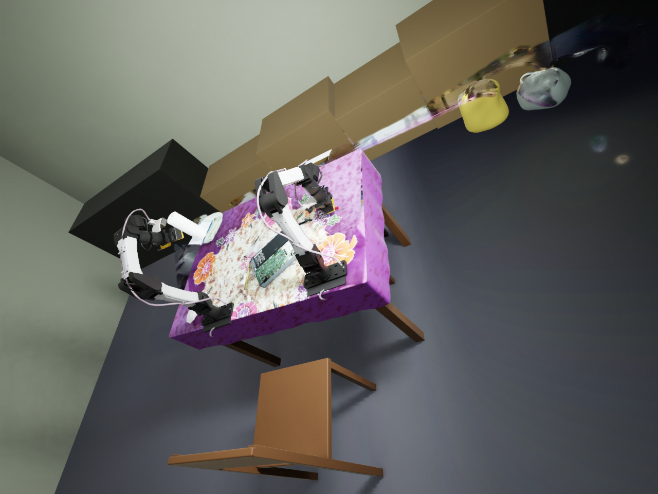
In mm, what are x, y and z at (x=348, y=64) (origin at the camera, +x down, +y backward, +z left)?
(-1441, -2813, -152)

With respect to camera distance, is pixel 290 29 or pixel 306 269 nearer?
pixel 306 269

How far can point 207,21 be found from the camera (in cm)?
256.9

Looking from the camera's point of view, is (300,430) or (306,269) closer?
(306,269)

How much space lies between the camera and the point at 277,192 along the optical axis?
1.22 meters

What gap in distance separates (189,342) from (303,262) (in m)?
0.97

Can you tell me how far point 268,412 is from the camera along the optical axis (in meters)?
1.62

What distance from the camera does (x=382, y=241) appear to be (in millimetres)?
1591

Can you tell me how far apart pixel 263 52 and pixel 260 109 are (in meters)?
0.49

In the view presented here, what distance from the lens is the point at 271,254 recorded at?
1.67m

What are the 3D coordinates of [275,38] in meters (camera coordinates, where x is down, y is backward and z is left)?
(-1.552, -2.662, 0.397)

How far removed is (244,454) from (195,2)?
109.69 inches

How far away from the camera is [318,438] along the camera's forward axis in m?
1.42

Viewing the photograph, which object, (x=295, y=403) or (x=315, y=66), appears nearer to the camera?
(x=295, y=403)

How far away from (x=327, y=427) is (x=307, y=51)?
258.3cm

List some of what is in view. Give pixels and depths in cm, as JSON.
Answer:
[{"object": "brown chair", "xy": [286, 424], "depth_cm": 153.0}, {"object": "folded pale green towel", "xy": [211, 233], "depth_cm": 212.8}]

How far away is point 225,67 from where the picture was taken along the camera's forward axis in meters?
2.83

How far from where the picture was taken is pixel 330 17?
2550 mm
